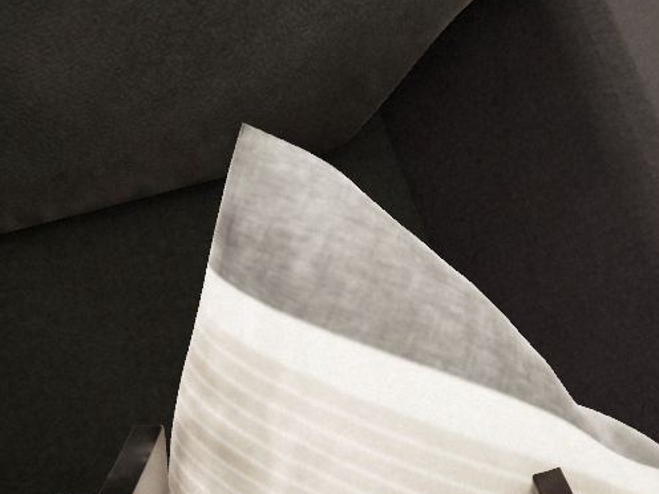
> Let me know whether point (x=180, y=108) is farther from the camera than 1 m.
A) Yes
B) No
B
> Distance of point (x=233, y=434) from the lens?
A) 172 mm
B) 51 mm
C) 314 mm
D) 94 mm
A
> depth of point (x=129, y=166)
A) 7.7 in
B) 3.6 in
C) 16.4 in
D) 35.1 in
C
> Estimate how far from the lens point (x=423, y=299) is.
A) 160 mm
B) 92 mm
A
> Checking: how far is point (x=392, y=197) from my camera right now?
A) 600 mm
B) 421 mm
A
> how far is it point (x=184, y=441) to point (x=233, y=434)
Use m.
0.019 m
